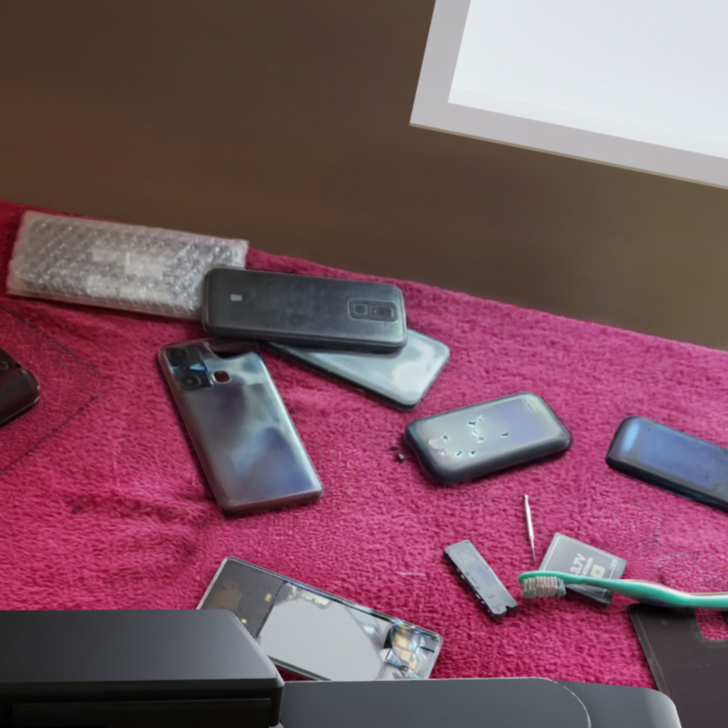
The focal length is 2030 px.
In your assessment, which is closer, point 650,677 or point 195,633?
point 195,633

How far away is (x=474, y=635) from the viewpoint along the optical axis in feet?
4.416

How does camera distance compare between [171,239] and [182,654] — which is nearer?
[182,654]

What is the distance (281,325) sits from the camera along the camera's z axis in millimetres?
1511

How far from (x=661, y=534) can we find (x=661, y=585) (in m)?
0.070

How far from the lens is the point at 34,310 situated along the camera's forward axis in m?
1.507

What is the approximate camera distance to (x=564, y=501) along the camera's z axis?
1.449 metres

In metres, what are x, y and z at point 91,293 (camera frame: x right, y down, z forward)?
(-0.204, -0.052, 1.515)

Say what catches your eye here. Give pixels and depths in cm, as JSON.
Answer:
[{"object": "grey speaker module", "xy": [471, 561], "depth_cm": 138.5}, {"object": "glossy grey phone", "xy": [239, 463], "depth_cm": 141.4}, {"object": "bubble wrapped package", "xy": [51, 243], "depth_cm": 154.3}]

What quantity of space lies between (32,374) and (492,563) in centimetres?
34.7

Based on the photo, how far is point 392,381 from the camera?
1.501 metres

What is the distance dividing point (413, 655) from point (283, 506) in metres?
0.152

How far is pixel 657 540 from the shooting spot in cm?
143.5

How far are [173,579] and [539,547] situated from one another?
25.9 cm

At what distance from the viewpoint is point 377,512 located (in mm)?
1413

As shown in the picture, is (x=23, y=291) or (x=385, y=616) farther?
(x=23, y=291)

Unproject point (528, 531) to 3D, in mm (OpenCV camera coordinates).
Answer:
(115, 117, 1416)

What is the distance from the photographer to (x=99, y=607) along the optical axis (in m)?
1.307
